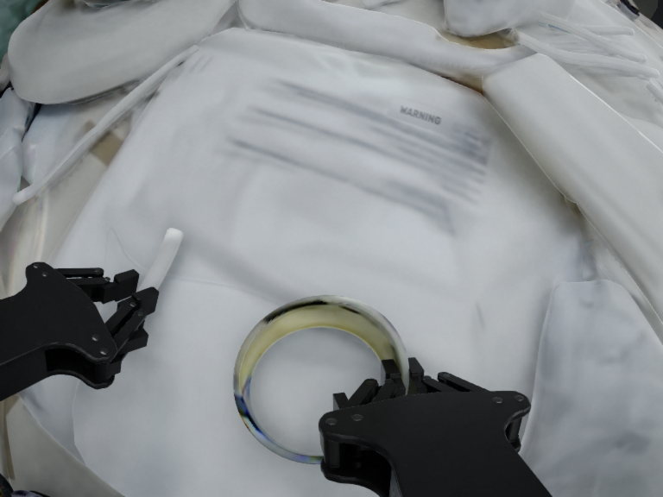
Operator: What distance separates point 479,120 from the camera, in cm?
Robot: That's 28.8 cm.
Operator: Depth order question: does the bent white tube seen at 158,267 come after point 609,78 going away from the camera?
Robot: no
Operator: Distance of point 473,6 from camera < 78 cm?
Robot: yes
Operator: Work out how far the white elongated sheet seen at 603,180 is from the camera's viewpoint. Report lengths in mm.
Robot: About 211 mm from the camera.
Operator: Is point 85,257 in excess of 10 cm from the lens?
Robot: yes
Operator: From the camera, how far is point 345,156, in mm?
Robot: Approximately 269 mm.
